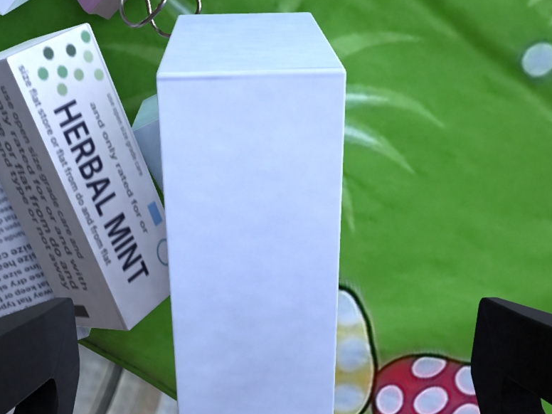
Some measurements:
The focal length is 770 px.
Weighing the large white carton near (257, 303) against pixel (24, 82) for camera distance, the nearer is the large white carton near (257, 303).
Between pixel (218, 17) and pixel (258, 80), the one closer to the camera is pixel (258, 80).
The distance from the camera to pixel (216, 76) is 13.3 centimetres.
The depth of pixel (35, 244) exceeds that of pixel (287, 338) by 4.5 centimetres.
